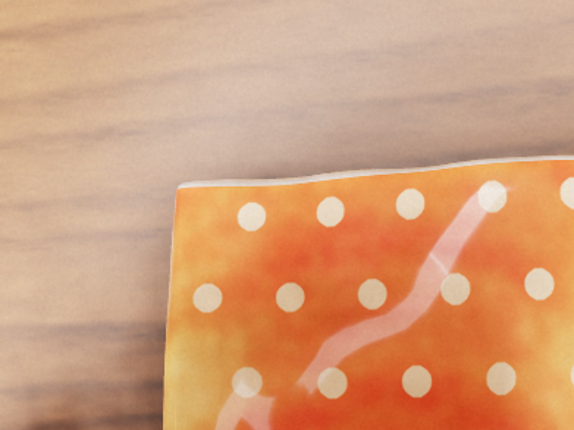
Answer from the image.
distance the surface at x=530, y=197 to the surface at x=289, y=33:
4.6 cm
the surface at x=19, y=281 / the surface at x=545, y=55 distance:
7.7 cm
range to the surface at x=530, y=197:
9.2 cm
